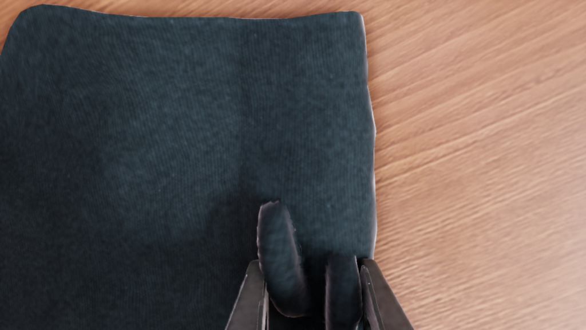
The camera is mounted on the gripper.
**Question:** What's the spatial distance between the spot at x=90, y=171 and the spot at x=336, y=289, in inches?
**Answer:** 4 in

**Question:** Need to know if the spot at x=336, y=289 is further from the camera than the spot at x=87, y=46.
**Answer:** no

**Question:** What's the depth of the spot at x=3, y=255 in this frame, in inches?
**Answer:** 6 in

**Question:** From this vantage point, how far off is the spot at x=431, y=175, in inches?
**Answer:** 5 in

